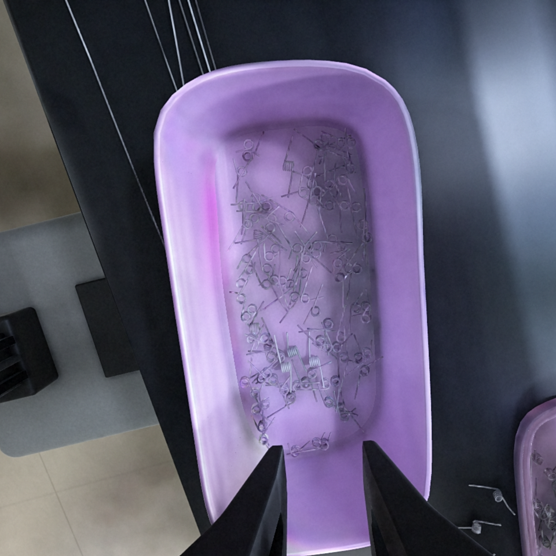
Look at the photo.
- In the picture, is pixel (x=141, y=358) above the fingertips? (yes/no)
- Yes.
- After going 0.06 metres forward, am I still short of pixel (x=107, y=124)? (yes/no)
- Yes.
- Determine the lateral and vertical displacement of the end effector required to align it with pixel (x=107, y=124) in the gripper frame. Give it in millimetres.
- 80 millimetres left, 78 millimetres up.
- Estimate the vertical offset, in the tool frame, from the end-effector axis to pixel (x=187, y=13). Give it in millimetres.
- 116 millimetres up.
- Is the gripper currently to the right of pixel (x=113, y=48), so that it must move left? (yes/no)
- Yes.
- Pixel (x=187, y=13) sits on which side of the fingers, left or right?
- Left.
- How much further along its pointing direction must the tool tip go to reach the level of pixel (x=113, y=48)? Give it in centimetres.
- Roughly 9.6 centimetres.
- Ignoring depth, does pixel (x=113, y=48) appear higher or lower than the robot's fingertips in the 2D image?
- Higher.
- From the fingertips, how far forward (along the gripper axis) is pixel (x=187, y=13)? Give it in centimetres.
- Roughly 9.8 centimetres.
